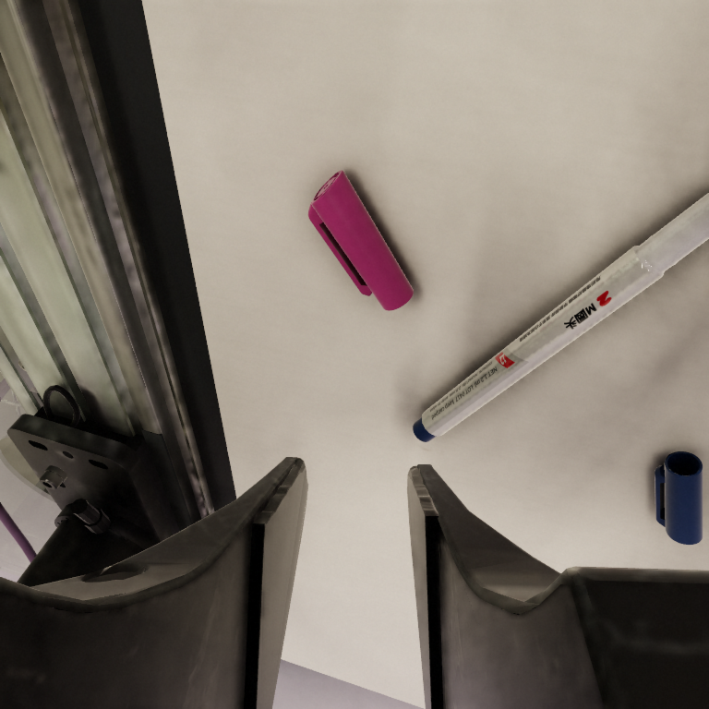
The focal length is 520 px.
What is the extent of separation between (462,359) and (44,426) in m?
0.219

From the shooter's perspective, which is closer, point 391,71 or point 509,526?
point 391,71

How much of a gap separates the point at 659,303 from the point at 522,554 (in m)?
0.094

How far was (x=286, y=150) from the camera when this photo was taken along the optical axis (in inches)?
5.64

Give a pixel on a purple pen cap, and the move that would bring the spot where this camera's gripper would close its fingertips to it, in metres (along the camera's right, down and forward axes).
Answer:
(345, 234), offset (-0.003, -0.060, -0.001)

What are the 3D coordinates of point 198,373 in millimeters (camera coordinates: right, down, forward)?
(-79, 10, 265)

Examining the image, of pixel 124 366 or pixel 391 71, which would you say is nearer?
pixel 391 71

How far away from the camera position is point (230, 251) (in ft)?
0.569

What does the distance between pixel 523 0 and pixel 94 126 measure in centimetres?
14.4

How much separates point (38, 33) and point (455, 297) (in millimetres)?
139

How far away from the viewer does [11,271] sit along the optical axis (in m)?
0.214

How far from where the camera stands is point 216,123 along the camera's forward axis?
0.143 meters

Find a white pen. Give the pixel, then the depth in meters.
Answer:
(574, 324), 0.143 meters

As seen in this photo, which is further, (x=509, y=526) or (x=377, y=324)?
(x=509, y=526)

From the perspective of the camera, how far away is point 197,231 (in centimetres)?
17.1

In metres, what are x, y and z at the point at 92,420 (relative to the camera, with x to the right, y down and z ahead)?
(-0.147, 0.037, 0.294)

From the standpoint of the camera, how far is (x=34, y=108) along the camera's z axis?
155 mm

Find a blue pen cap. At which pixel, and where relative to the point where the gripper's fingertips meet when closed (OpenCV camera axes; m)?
(682, 465), offset (0.113, 0.011, 0.038)

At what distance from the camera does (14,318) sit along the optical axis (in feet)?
0.766

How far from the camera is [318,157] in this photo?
0.142 meters
